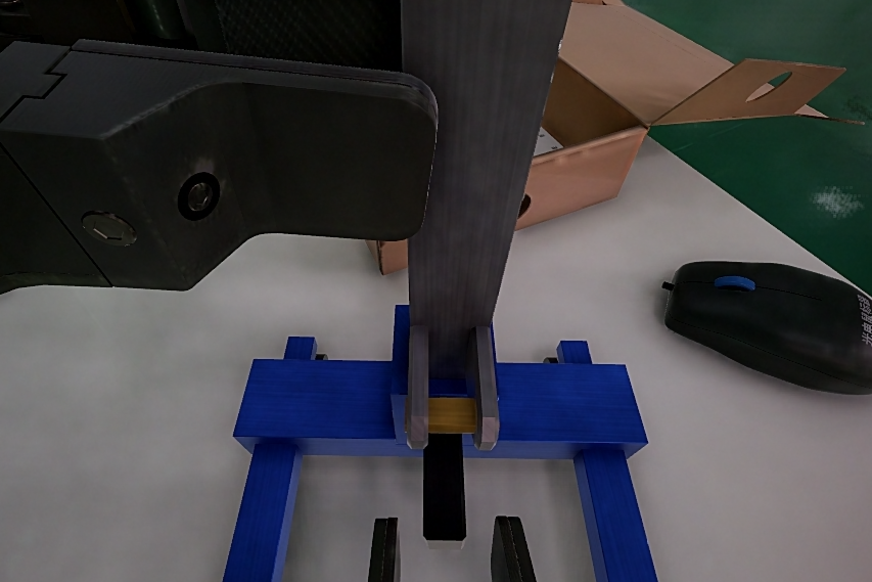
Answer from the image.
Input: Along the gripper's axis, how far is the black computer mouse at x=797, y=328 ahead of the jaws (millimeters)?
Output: 102 mm forward.
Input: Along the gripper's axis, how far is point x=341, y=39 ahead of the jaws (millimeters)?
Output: 17 mm forward.
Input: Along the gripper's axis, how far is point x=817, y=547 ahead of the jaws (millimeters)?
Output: 44 mm forward.
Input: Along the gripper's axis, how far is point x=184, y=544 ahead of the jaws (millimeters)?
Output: 45 mm forward.
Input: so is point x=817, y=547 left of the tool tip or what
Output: no
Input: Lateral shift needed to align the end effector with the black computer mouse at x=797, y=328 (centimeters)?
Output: From here, 16.8 cm to the right.
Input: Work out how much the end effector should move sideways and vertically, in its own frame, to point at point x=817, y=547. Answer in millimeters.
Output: The gripper should go 155 mm to the right and 67 mm down.
